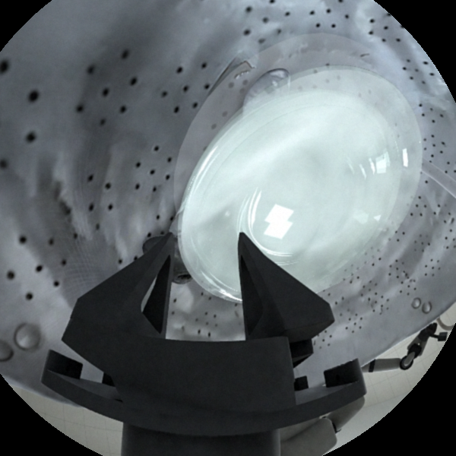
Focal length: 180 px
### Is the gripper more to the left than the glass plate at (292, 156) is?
Yes.

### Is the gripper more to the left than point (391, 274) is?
Yes.

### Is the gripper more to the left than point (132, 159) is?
No.

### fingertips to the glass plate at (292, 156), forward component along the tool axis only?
0.021 meters.

